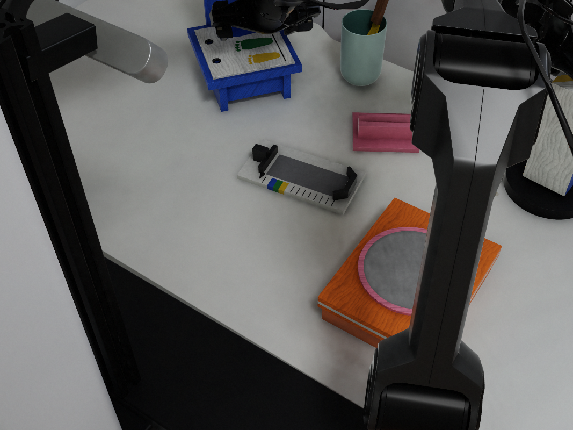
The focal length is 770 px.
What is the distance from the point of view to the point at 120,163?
3.747 feet

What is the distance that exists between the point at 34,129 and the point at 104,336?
0.871ft

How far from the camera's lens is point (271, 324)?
37.37 inches

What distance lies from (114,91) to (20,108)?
74.6 centimetres

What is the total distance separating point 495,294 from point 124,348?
47.5cm

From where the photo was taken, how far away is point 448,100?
55.1 cm

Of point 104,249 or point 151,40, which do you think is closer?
point 104,249

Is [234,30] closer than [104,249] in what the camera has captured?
No

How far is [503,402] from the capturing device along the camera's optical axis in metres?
0.875

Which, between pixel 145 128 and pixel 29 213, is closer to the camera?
pixel 29 213

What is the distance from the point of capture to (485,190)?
21.67 inches

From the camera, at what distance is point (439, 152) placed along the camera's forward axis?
0.566 m

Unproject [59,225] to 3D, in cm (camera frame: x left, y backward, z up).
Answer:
(18.3, -62.0, -0.8)

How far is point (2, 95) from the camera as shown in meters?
0.532

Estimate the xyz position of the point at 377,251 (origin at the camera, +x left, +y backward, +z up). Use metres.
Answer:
(-0.114, -0.956, -0.046)

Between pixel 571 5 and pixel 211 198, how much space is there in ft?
1.744

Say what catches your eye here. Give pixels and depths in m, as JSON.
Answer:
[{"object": "utensil", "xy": [381, 12], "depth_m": 1.188}, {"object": "small blue seat", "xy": [230, 85], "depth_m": 1.177}, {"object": "teal cup", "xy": [363, 62], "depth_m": 1.206}, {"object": "gauge", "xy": [316, 185], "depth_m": 1.096}]

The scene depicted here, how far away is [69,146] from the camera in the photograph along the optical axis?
1.914 ft
